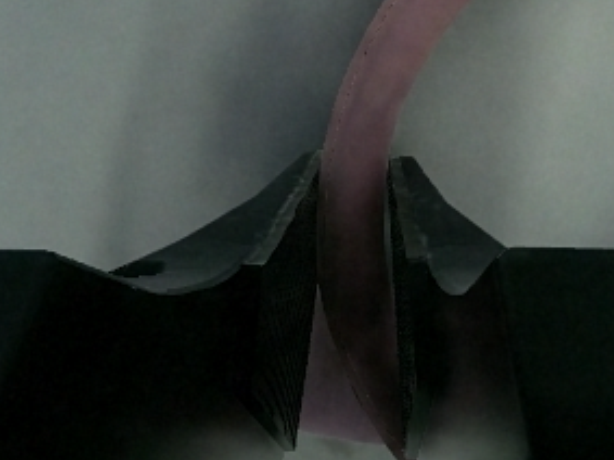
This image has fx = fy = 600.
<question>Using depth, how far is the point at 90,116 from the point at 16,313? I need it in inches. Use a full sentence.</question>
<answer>The straight-line distance between the point at 90,116 and the point at 16,313 is 5.7 inches.</answer>
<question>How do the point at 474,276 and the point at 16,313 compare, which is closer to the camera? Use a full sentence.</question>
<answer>For the point at 474,276 versus the point at 16,313, closer to the camera is the point at 16,313.</answer>
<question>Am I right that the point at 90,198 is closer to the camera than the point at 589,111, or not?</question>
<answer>no</answer>
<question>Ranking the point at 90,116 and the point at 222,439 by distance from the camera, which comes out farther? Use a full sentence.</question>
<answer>Given the point at 90,116 and the point at 222,439, the farther one from the lens is the point at 90,116.</answer>
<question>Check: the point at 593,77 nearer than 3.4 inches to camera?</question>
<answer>no</answer>
